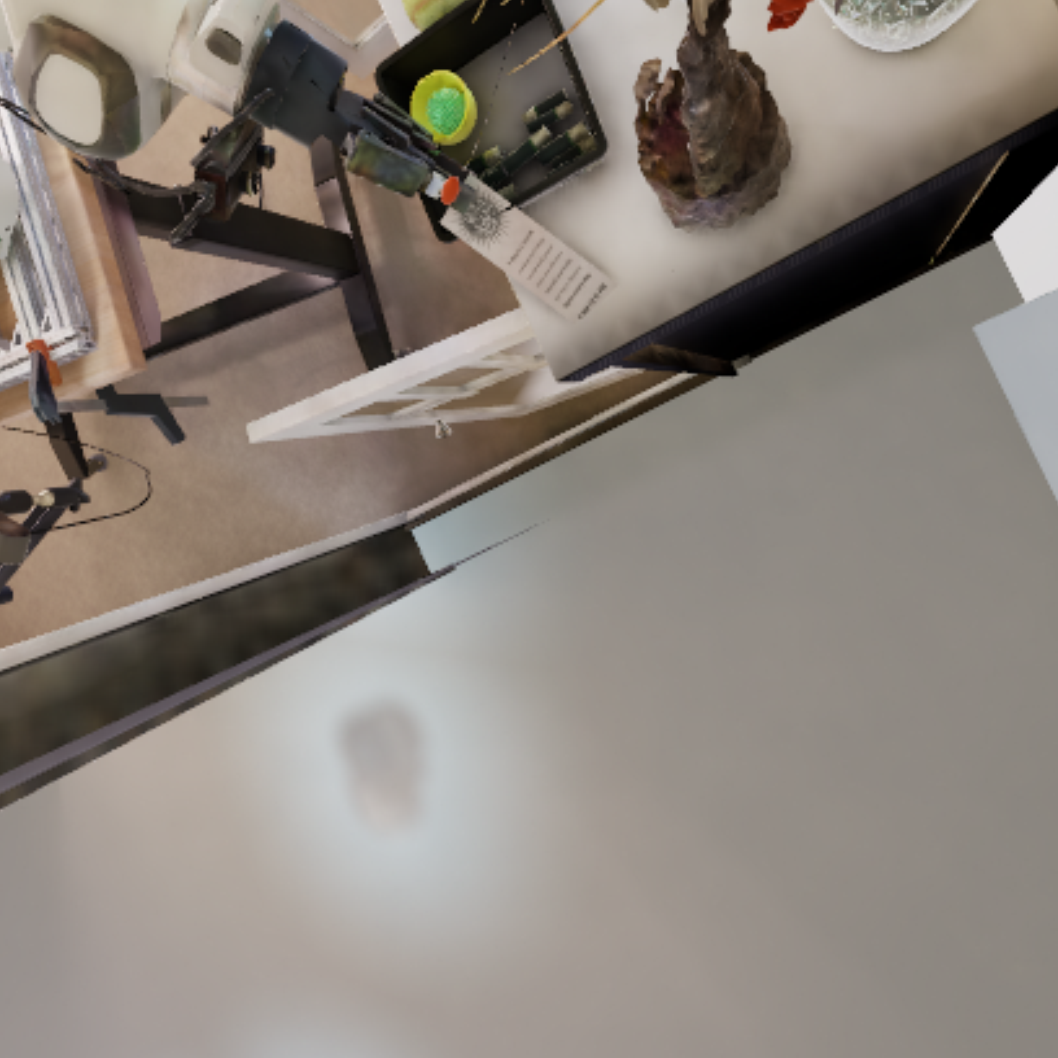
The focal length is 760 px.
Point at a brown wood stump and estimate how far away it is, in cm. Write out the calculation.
Position in the image: (732, 164)
Opposite edges: (635, 118), (764, 73)
Apparent span = √((764 − 635)² + (118 − 73)²) = 137 px
True span ≈ 9.5 cm
Depth = focal length × true span ÷ apparent span = 760 × 9.5 ÷ 137 = 52.7 cm
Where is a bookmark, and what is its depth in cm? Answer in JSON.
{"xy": [553, 281], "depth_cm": 67.8}
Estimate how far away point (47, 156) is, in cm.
116.6
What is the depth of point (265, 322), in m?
2.12
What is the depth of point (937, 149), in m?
0.57
